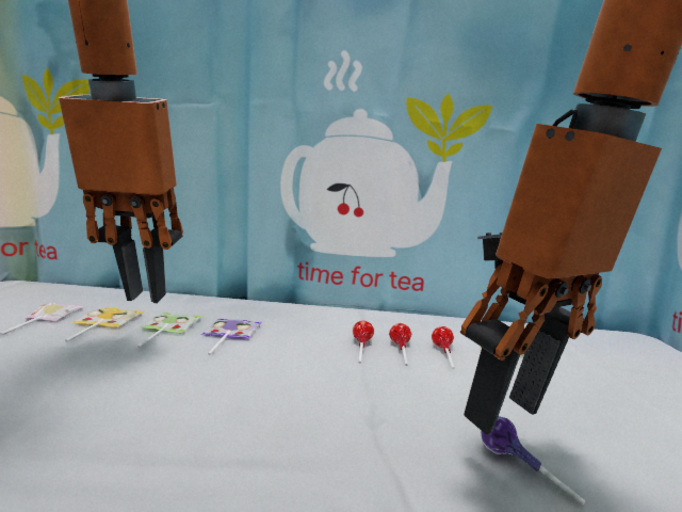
How far into the scene is the orange flat wrapped lollipop at (108, 316), counting from the camera? Use millimetres.
530
How much more remote from the camera is the spot at pixel (178, 342) than the spot at pixel (208, 453)? Use millimetres.
184
camera-to-purple round lollipop at (503, 428) minus camera-to-spot at pixel (535, 138)? Use millimetres.
68
does the green flat wrapped lollipop at (167, 318) sit further than 800 mm away from the lens
no
Give the depth of the spot at pixel (59, 402) relative to the camera. Use millimetres.
347
Which lies at the greater depth: the pink flat wrapped lollipop at (62, 309) or the spot at pixel (546, 411)?
pink flat wrapped lollipop at (62, 309)
Taking depth into account, what's the distance between the purple flat wrapped lollipop at (226, 329) and the pink flat wrapped lollipop at (62, 309)? Use millimetres.
213
Quick one: the spot at pixel (658, 489) nearer the lens than the red round lollipop at (361, 331)?
yes
